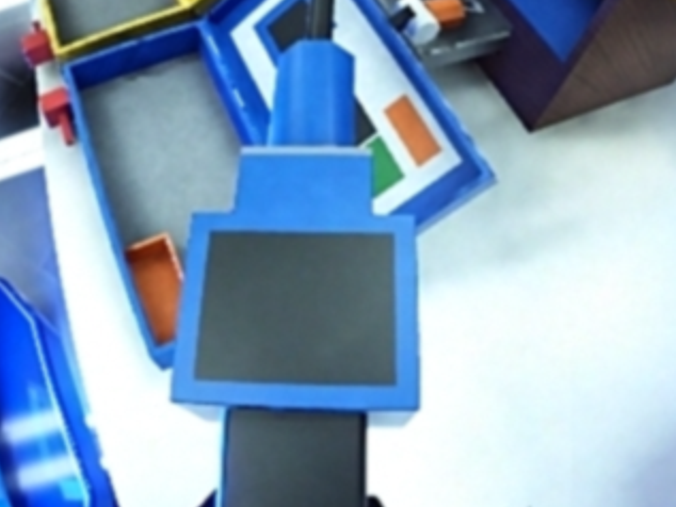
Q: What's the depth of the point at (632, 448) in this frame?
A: 22.9 cm.
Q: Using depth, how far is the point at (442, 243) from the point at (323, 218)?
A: 16.6 cm.
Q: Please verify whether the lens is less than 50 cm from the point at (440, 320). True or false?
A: True.
